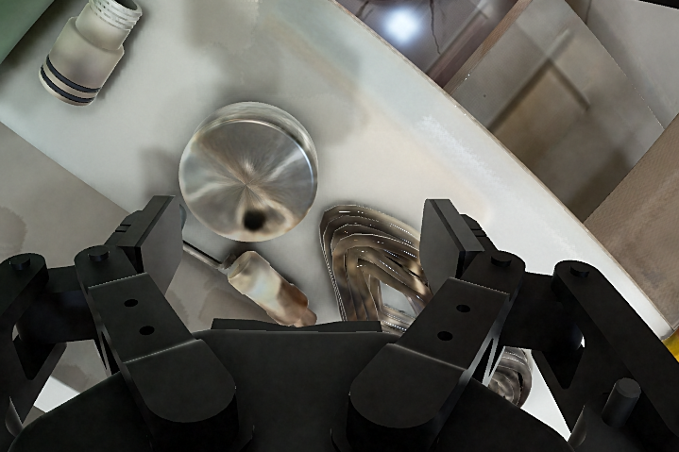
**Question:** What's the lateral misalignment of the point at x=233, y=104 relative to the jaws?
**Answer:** Should be 2.8 centimetres left.

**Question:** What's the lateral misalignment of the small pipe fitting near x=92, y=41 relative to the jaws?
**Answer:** Should be 7.7 centimetres left.

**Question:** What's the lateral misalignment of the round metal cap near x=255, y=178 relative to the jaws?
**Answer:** Should be 1.8 centimetres left.

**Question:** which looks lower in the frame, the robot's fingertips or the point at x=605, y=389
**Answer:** The point at x=605, y=389 is lower in the frame.

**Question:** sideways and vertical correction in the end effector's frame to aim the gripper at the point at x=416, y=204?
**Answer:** You'd move 5.1 centimetres right and 1.9 centimetres down.

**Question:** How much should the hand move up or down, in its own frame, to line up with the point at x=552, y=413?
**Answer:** It's 18.4 centimetres down in the gripper's frame.

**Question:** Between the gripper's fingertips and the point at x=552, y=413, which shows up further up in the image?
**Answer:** The gripper's fingertips are further up in the image.

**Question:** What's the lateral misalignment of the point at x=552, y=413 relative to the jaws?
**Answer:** Should be 17.6 centimetres right.

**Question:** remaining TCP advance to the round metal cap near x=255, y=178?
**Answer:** 3.9 centimetres in the pointing direction.

